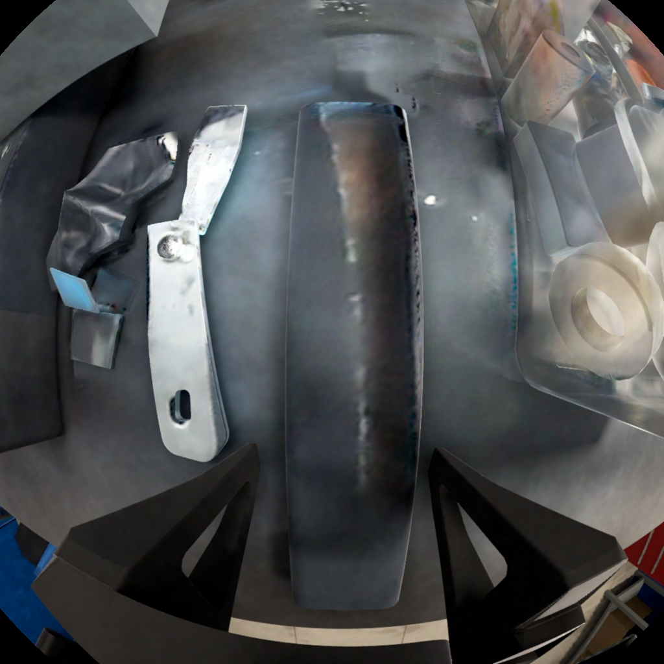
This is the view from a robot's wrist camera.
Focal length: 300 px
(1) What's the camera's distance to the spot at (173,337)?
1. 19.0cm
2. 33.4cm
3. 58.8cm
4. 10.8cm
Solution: 4. 10.8cm
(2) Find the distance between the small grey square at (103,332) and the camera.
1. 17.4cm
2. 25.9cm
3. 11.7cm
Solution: 3. 11.7cm
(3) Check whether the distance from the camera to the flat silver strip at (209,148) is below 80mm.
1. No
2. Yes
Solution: 1. No
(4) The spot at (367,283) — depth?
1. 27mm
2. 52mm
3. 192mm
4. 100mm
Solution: 4. 100mm
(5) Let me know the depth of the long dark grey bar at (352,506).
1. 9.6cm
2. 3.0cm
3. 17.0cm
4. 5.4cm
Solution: 1. 9.6cm
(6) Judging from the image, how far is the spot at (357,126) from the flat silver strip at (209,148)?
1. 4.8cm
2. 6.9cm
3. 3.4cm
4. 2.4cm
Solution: 2. 6.9cm
